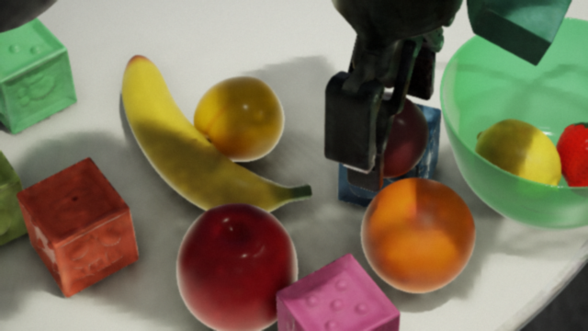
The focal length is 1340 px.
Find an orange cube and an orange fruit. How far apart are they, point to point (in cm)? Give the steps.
Orange cube: pixel (65, 206), depth ≈ 83.8 cm
Orange fruit: pixel (408, 221), depth ≈ 80.4 cm
Difference in the image plane ≈ 21.2 cm
Depth difference = 83.8 - 80.4 = 3.4 cm
Total distance = √(difference in the image plane² + depth difference²) = √(21.2² + 3.4²) = 21.5 cm
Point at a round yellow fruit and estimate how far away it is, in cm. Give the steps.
Pixel: (243, 120)
Edges: (211, 87), (274, 147)
Size in pixels = √((274 - 211)² + (147 - 87)²) = 87 px
True size ≈ 5.9 cm
Depth = focal length × true size / size in pixels = 1340 × 5.9 / 87 = 90.9 cm
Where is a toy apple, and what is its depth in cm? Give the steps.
Pixel: (240, 277)
Edges: (176, 267), (297, 267)
Size in pixels = 297 - 176 = 121 px
True size ≈ 7.3 cm
Depth = focal length × true size / size in pixels = 1340 × 7.3 / 121 = 80.8 cm
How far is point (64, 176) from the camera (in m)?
0.853
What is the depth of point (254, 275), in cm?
78.6
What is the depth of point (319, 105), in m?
0.961
